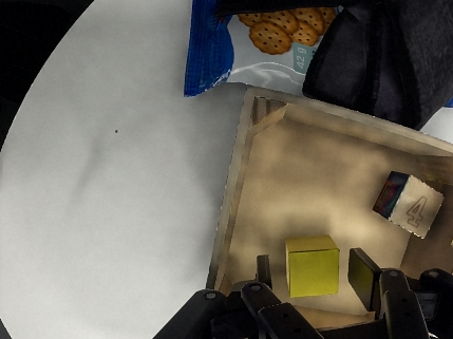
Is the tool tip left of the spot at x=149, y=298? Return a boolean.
False
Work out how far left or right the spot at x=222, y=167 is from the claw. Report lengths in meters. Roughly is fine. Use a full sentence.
With respect to the gripper tips, the lateral displacement of the spot at x=222, y=167 is 0.05 meters to the left.
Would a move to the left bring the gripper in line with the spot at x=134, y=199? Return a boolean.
True
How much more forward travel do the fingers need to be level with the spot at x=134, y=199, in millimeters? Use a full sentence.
Depth-wise, along the approach, the spot at x=134, y=199 lies in front of the fingers by 34 millimeters.
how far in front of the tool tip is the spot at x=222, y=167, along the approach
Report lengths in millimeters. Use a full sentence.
In the pointing direction, the distance still to close between the jaws and the spot at x=222, y=167 is 32 millimeters.
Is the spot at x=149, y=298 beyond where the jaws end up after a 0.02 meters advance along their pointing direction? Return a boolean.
True
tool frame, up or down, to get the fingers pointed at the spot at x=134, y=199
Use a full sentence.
In the tool frame, pointing straight at the spot at x=134, y=199 requires the gripper to move up.
